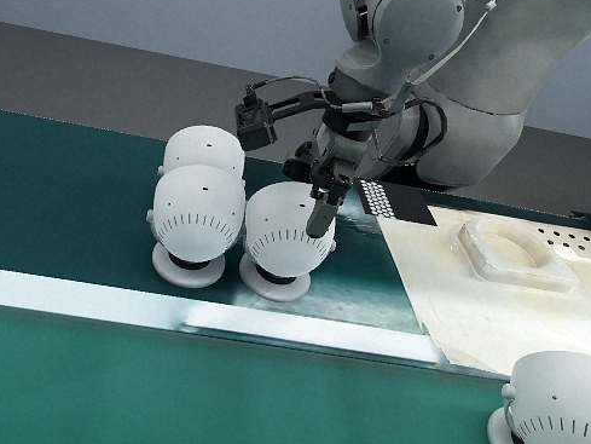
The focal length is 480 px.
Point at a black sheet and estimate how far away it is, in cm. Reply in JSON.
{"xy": [380, 197], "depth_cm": 85.5}
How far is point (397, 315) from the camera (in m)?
0.631
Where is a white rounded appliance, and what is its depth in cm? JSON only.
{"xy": [209, 222], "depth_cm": 55.3}
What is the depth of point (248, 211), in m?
0.603
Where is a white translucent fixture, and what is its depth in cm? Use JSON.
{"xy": [486, 258], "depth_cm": 72.5}
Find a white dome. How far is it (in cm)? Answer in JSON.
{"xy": [548, 398], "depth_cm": 44.4}
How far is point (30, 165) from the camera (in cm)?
74.0
